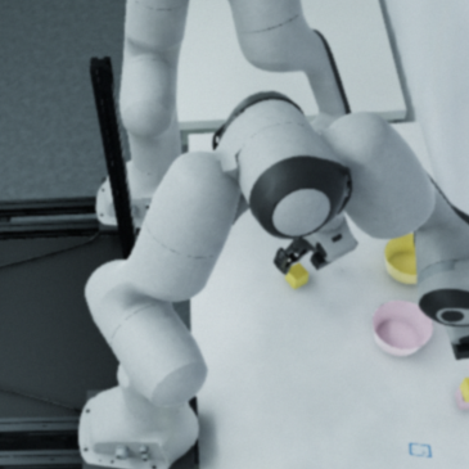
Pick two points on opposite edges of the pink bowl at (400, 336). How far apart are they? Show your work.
True span ≈ 11.6 cm
Edge pixels: (372, 328), (432, 328)
Span in pixels = 432 - 372 = 60 px
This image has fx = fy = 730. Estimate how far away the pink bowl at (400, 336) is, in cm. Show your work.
Distance from the camera = focal length · true span / span in pixels = 730 · 11.6 / 60 = 141.1 cm
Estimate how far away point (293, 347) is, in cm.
150.9
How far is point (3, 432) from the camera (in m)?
1.451
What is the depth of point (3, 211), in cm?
178.2
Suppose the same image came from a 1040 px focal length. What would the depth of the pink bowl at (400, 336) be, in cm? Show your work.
Distance from the camera = focal length · true span / span in pixels = 1040 · 11.6 / 60 = 201.1 cm
